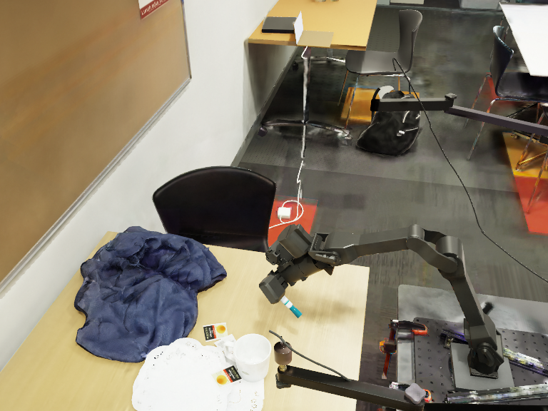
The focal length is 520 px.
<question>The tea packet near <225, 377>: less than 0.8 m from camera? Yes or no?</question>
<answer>No</answer>
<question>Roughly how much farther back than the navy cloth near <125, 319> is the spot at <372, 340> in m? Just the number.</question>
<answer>0.93</answer>
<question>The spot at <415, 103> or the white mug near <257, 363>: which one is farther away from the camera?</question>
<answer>spot at <415, 103></answer>
